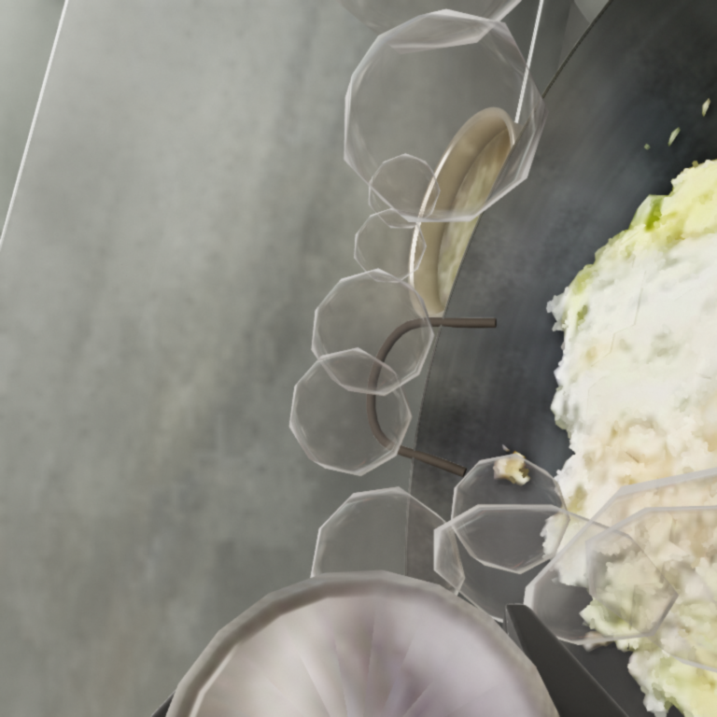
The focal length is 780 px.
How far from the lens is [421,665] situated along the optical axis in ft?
0.200

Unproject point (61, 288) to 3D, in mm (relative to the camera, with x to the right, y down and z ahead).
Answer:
(-269, -63, 709)

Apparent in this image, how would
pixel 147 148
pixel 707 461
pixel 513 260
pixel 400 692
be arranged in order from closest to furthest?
pixel 400 692 → pixel 707 461 → pixel 513 260 → pixel 147 148

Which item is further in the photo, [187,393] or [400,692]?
[187,393]

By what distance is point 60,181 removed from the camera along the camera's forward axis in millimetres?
711

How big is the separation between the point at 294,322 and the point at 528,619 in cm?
67.9

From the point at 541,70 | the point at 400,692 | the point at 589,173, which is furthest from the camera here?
the point at 541,70

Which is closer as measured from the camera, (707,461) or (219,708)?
(219,708)

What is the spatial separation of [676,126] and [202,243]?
1.508 ft

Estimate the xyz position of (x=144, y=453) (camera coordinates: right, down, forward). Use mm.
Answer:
(-198, 88, 725)

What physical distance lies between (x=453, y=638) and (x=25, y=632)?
73.2cm

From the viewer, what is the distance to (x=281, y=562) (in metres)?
0.759

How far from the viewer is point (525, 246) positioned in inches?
19.34

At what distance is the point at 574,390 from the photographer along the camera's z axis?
449 millimetres

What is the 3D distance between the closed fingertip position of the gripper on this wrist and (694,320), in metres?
0.303

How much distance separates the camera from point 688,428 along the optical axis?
1.180ft

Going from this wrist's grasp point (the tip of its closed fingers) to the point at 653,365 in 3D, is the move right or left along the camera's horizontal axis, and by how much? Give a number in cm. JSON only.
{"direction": "right", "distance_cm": 14.5}

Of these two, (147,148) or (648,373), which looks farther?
(147,148)

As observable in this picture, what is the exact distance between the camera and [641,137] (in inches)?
16.94

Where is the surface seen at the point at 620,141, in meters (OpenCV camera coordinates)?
(0.147, -0.122, 0.440)

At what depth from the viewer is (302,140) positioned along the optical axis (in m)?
0.778

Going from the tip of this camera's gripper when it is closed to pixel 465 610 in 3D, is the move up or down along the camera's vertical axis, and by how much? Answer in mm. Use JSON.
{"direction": "up", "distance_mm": 19}

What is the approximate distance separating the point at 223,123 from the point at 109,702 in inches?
21.60

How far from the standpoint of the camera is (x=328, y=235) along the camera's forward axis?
2.566 ft

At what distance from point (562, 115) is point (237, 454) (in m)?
0.442

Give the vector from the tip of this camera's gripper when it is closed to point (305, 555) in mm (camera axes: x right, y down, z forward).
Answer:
(-55, 153, 655)

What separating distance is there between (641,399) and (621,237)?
10.0cm
